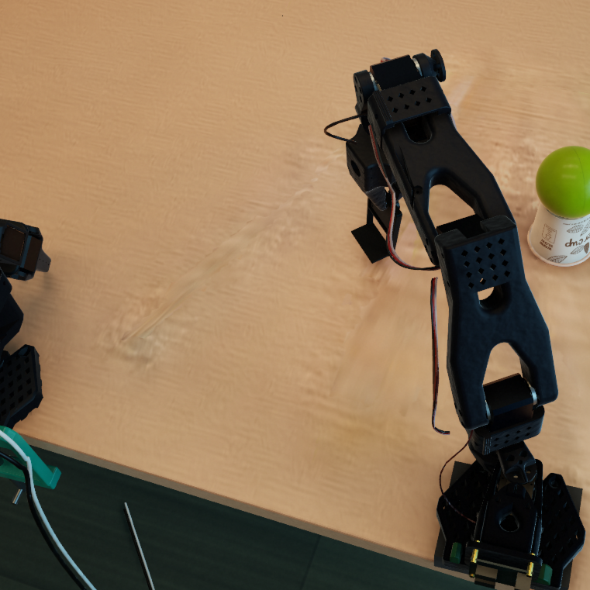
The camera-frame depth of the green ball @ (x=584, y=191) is 0.80 m.
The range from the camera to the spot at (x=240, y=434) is 0.83 m.
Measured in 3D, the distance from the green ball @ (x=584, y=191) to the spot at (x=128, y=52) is 0.56 m.
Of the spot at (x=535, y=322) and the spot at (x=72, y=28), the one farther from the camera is the spot at (x=72, y=28).
